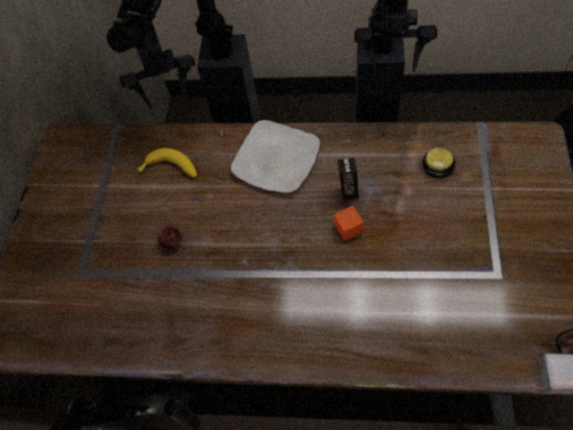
- I'm checking: the push button at column 440, row 159 further than 2.6 m from the camera?
A: No
B: Yes
- A
- How far from the camera would you say the white plate at column 268, row 169 is?
A: 2.8 m
B: 1.5 m
- B
- What's nearer the camera in this picture, the yellow banana at column 166, row 156 or the point at column 443, row 291?
A: the yellow banana at column 166, row 156
B: the point at column 443, row 291
- B
- Check which of the point at column 48, row 310 and the point at column 88, row 4 is farther from the camera.
A: the point at column 48, row 310
B: the point at column 88, row 4
- B
